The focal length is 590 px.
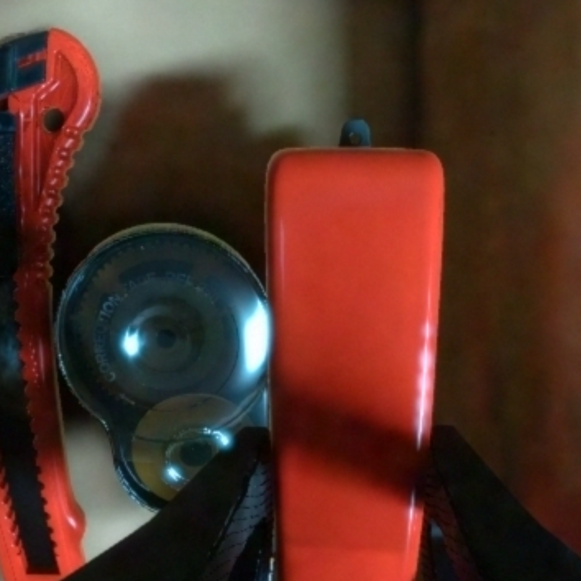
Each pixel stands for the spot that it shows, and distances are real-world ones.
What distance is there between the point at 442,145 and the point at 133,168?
2.66 inches

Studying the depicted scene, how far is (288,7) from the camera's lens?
12.2 cm

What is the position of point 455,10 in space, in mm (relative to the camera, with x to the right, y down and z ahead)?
(34, -58, 110)

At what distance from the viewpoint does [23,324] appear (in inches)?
4.64

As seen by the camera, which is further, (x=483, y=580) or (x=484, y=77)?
(x=484, y=77)

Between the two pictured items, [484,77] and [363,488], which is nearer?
[363,488]

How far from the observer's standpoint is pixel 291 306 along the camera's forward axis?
0.246 ft

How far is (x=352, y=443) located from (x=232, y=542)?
2.1 centimetres

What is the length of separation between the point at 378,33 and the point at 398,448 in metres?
0.10

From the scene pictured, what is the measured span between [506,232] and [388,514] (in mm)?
55

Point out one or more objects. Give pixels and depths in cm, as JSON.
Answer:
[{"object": "red stapler", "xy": [360, 475], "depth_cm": 7.6}]

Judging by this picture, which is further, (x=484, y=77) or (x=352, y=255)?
(x=484, y=77)

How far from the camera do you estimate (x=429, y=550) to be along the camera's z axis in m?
0.08

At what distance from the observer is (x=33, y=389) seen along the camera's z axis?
12.1 cm

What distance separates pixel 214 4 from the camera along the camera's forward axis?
0.390 feet

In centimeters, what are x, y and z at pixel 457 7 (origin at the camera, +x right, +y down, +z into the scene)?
(3.4, -5.9, 10.9)

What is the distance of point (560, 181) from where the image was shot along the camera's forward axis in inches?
3.37

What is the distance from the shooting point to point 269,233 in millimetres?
75
